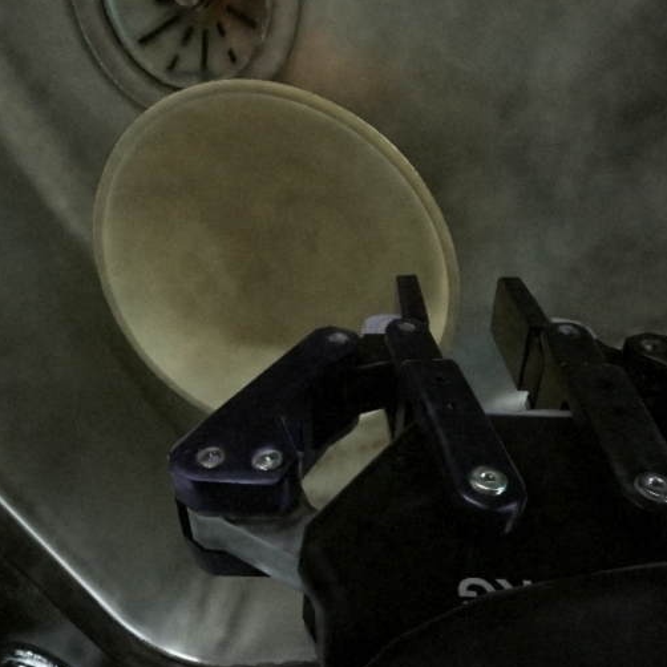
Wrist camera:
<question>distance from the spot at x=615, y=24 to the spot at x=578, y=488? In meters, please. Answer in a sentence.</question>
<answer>Measured point to point, the spot at x=615, y=24 and the spot at x=578, y=488 are 0.191 m apart.</answer>
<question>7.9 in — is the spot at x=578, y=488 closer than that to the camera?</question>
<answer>yes</answer>
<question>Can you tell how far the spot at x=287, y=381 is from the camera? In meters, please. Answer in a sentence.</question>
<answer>Along the camera's viewing axis, the spot at x=287, y=381 is 0.105 m out.</answer>
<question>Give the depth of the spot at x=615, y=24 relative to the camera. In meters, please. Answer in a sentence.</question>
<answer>The spot at x=615, y=24 appears at a camera distance of 0.185 m.</answer>
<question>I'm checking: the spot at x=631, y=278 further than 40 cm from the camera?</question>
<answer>no</answer>
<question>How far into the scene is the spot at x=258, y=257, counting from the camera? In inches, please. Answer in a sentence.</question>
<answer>Relative to the camera, the spot at x=258, y=257 sits at a depth of 10.3 in.</answer>
